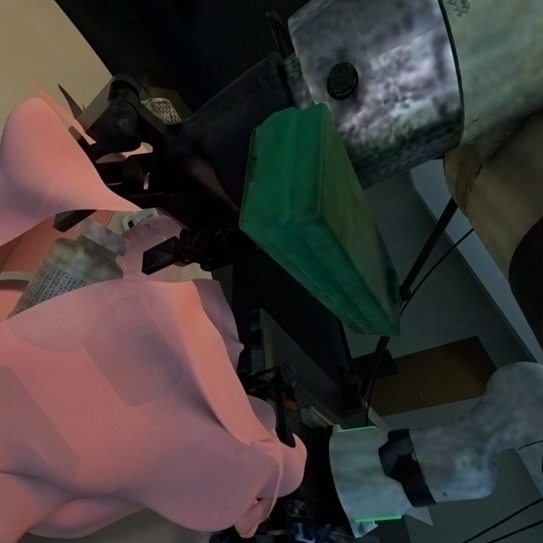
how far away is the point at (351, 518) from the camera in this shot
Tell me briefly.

About 521 millimetres from the camera.

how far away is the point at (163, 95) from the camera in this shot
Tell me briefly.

About 1454 millimetres from the camera.

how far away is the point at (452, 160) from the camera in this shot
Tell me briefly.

About 207 millimetres from the camera.

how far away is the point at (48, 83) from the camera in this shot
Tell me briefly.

About 367 millimetres from the camera.

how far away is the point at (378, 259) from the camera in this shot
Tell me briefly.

About 142 millimetres from the camera.

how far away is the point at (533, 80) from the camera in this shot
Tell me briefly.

About 130 millimetres from the camera.

